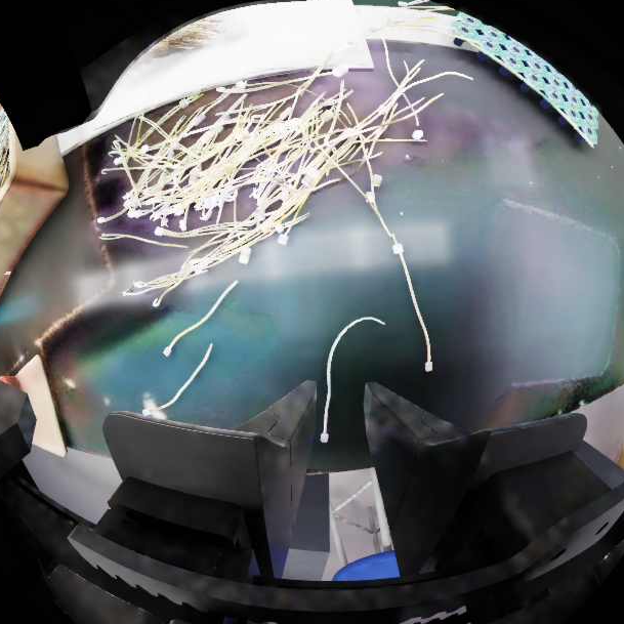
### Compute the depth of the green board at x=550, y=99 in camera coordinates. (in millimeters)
It's about 95 mm away.

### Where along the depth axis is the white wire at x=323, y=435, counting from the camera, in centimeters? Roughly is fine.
I'd estimate 14 cm.

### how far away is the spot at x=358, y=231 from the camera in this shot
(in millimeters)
Close to 133 mm.

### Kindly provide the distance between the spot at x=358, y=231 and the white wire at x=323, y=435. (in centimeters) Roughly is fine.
I get 11 cm.

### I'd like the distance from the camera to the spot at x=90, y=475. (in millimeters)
I'd estimate 967 mm.

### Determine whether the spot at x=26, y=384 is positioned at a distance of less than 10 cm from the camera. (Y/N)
N

